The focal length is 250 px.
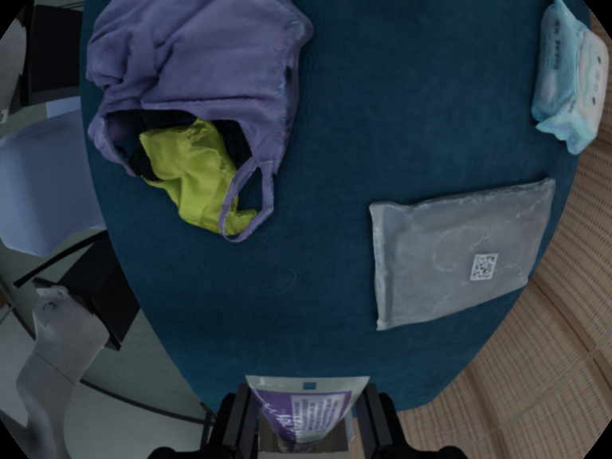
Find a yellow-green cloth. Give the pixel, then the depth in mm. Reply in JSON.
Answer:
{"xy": [176, 149], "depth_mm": 174}

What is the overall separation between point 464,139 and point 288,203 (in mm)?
199

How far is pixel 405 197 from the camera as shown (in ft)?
0.801

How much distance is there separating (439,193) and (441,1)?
206 mm

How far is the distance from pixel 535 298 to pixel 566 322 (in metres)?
0.150

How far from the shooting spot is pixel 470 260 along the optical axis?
0.811 ft

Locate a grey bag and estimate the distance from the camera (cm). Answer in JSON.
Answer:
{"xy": [491, 233], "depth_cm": 23.2}

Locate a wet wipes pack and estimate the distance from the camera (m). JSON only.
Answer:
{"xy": [552, 111], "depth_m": 0.152}

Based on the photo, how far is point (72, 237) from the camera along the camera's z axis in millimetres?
1058

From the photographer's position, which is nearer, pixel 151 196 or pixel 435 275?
pixel 151 196

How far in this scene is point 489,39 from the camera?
0.152 metres

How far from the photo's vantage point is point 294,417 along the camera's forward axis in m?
0.098

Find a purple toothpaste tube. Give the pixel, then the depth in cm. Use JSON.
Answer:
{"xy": [293, 411], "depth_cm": 9.6}

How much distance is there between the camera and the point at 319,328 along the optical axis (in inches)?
13.66

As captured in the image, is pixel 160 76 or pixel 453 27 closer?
pixel 160 76

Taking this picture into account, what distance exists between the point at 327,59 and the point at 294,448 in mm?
303

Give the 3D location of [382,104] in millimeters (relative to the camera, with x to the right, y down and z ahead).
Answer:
(69, -113, 197)

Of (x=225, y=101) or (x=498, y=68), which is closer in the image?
(x=225, y=101)

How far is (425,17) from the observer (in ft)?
0.493

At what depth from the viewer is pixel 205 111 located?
5.65 inches

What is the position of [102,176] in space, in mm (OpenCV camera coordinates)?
(-239, -62, 218)
